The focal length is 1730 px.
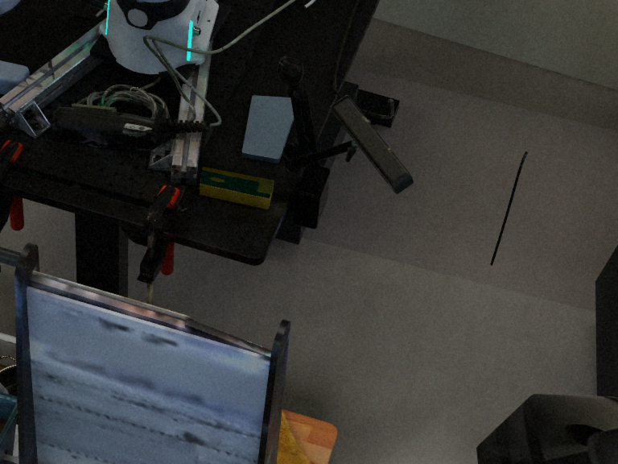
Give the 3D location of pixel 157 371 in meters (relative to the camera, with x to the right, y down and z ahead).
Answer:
(-0.196, 0.181, 2.233)

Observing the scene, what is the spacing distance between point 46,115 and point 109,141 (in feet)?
0.384

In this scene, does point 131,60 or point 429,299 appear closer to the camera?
point 131,60

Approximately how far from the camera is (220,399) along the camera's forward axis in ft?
7.334

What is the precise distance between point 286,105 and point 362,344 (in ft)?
2.530

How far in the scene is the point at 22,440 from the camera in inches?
93.85

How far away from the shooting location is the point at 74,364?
2278 millimetres

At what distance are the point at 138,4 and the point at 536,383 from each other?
4.012ft

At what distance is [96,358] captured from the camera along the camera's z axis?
2.251 m

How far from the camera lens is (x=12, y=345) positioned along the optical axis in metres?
2.726

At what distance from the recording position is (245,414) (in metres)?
2.244

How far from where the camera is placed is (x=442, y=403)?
341.4cm

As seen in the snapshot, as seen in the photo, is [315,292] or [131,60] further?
[315,292]

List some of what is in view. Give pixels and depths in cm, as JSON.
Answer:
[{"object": "small carton", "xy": [236, 192], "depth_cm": 272.0}, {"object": "handheld controller", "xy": [67, 118], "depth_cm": 275.3}, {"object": "light blue-grey block", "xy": [262, 137], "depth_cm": 282.2}, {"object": "thin cable", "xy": [204, 101], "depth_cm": 274.2}]

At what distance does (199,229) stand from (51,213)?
3.388 feet

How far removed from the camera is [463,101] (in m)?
3.990

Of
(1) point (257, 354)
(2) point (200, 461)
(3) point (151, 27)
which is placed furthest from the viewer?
(3) point (151, 27)

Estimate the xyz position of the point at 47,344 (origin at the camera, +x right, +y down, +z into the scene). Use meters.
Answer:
(-0.342, 0.147, 2.262)
